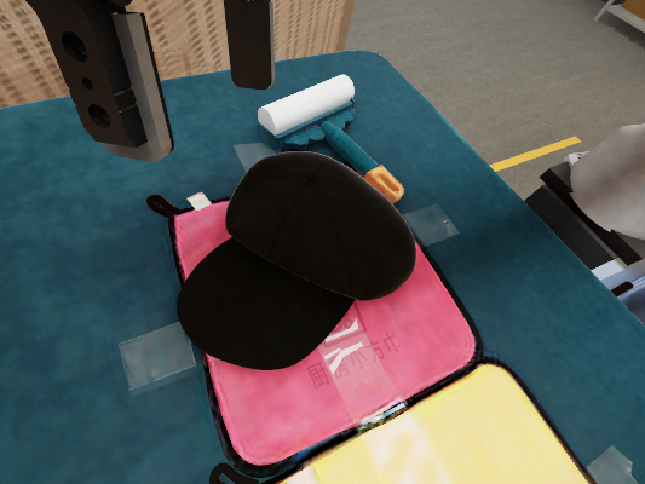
The scene depth at the surface at <214, 200> is 15.5 inches.
Measured from the camera, the surface at <246, 223> is 12.1 inches away.
When the pink cloth seen at <374, 355> and the surface at <88, 21> are compared by camera distance, the farther is the pink cloth seen at <374, 355>.
The distance between the lens and the surface at <494, 230> is 18.0 inches.
